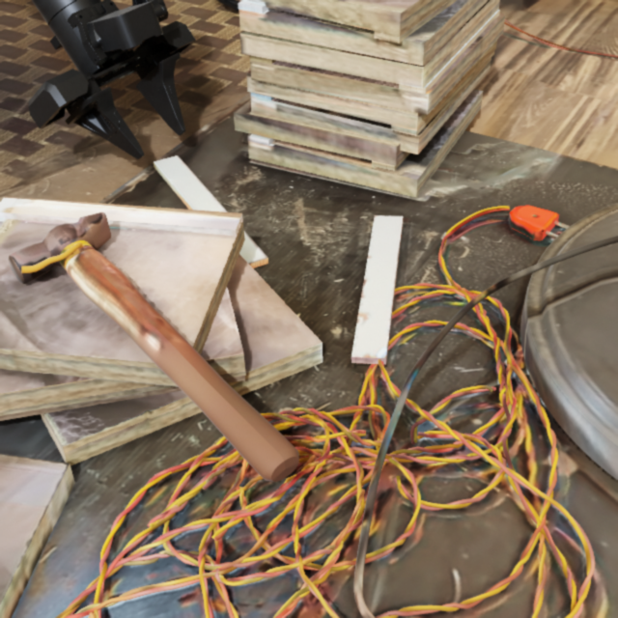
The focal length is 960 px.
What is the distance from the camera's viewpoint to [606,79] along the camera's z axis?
118.1cm

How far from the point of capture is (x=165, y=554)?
60.9 cm

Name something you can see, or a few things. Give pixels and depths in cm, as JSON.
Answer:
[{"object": "white wooden strip", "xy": [200, 195], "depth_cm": 94.7}, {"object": "tangled extension cord", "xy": [358, 467], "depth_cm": 64.5}]

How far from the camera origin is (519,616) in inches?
22.66

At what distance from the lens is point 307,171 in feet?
3.22

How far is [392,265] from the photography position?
841 millimetres

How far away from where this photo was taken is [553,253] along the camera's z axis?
80.5 centimetres

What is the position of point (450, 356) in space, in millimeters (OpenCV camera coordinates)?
(113, 38, 761)

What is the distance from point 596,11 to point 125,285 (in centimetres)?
94.0

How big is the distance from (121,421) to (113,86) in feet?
2.05

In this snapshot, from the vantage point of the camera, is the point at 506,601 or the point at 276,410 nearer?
the point at 506,601

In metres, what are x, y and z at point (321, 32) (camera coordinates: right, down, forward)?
(0.011, -0.254, 0.878)

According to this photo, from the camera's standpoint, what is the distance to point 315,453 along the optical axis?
0.66 m

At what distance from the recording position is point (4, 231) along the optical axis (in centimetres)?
79.3

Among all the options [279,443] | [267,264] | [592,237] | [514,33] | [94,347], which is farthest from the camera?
[514,33]

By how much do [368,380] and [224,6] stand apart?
2.728 ft

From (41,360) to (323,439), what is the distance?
207 millimetres

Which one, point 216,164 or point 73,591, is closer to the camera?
point 73,591
